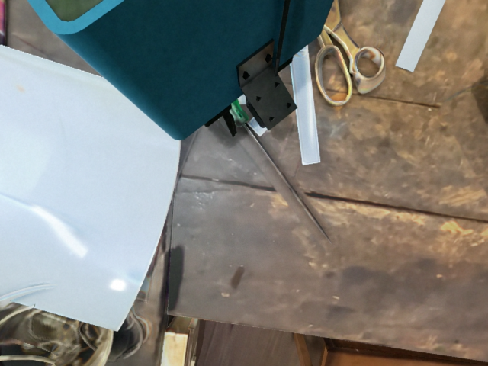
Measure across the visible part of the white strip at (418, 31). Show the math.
Real span ~ 2.3 cm
Opposite edges: (411, 28), (428, 36)
Apparent span = sqrt((428 - 411)**2 + (36 - 28)**2) = 19 px
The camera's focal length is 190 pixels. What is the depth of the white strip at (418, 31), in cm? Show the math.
Depth = focal length * real span / apparent span = 190 * 2.3 / 19 = 23.0 cm
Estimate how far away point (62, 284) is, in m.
0.243
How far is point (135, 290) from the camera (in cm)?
25.5
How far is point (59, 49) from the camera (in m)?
0.228
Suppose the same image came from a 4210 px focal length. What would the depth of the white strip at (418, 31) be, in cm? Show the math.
Depth = focal length * real span / apparent span = 4210 * 2.3 / 19 = 509.6 cm
